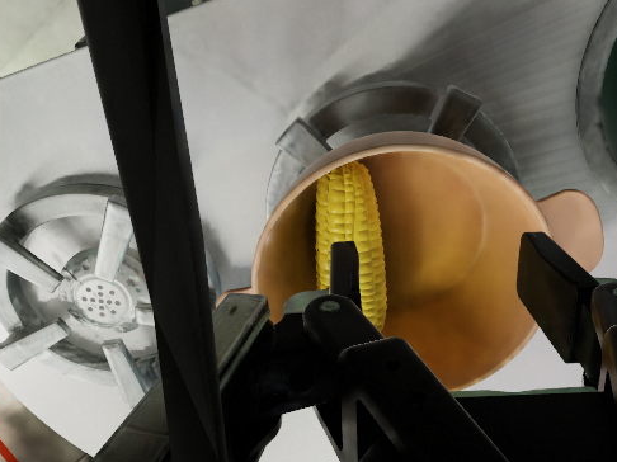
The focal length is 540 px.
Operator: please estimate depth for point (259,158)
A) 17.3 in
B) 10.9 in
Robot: B)
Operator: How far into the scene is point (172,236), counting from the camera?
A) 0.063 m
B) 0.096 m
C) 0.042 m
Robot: C)
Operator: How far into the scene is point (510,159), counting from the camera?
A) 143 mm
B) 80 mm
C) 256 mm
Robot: C)
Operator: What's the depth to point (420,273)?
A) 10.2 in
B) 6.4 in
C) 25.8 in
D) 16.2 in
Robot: A)
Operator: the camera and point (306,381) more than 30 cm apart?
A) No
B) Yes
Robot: A)
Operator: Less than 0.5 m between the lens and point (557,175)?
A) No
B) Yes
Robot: B)
